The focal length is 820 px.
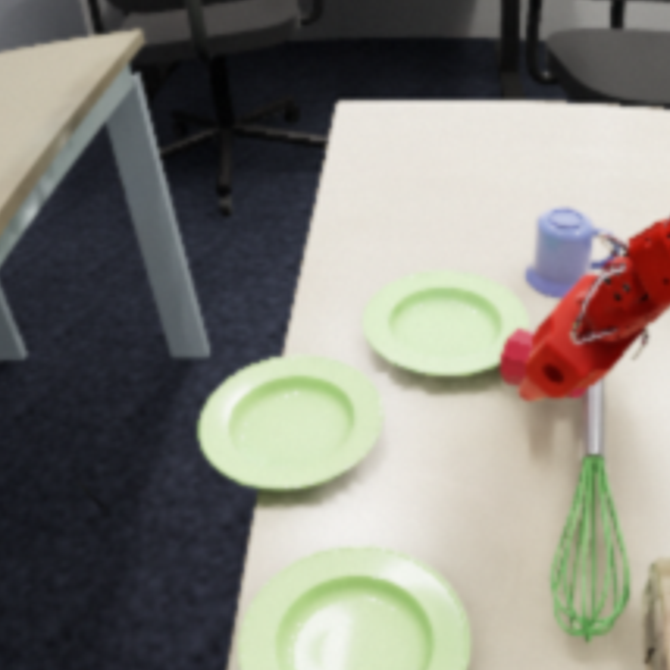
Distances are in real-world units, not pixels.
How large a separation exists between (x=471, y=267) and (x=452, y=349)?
11.3 cm

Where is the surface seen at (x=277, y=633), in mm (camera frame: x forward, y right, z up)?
(425, -32, -163)

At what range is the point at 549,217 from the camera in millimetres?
640

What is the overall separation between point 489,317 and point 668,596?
0.290 meters

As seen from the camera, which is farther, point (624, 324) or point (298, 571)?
point (298, 571)

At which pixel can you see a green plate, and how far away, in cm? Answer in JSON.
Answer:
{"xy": [280, 414], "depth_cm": 57.3}

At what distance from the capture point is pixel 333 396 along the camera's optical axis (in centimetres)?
57.9

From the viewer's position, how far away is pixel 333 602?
1.478ft

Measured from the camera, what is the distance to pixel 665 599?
392 mm

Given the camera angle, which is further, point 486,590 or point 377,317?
point 377,317

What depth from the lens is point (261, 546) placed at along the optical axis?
1.606 ft

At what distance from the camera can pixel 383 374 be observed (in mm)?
601

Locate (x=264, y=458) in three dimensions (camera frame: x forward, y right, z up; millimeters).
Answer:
(543, -47, -83)

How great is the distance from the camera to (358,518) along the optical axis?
501mm

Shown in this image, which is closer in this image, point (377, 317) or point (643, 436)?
point (643, 436)

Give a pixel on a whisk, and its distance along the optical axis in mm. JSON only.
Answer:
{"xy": [596, 436], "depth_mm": 507}

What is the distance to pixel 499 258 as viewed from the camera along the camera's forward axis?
27.79 inches

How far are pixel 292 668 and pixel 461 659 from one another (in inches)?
3.68

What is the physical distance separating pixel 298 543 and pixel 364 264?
0.972ft
